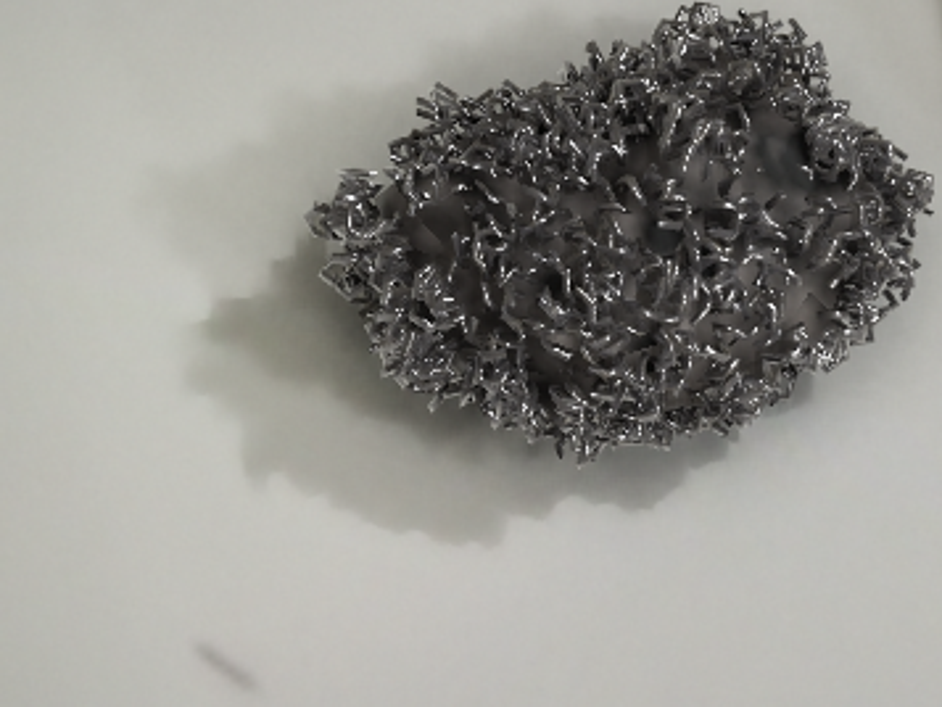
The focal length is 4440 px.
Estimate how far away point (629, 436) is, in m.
0.496
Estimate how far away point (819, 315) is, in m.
0.494
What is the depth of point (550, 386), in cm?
48.4
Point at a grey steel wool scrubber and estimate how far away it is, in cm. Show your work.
Location: (729, 183)
Endpoints: (364, 327), (907, 158)
Apparent size = sqrt((907 - 364)^2 + (327 - 158)^2) = 569 px
Actual size ≈ 6.3 cm
Depth = focal length * actual size / apparent size = 4440 * 6.3 / 569 = 49.2 cm
